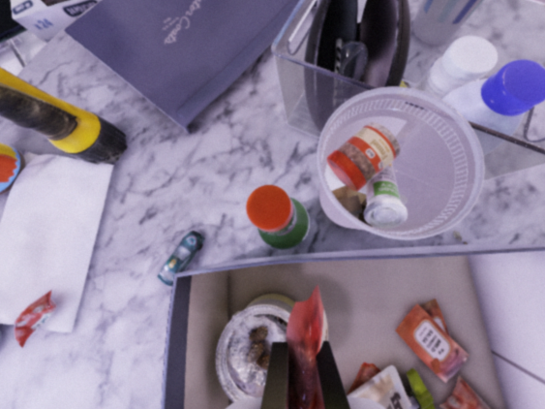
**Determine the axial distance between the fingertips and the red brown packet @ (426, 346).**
5.9 inches.

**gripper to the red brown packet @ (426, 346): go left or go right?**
Right.

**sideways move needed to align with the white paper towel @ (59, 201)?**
Left by 13.4 inches.

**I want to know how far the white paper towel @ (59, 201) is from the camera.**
11.7 inches.

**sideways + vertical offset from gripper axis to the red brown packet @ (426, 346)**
Right by 5.7 inches, down by 3.0 inches.

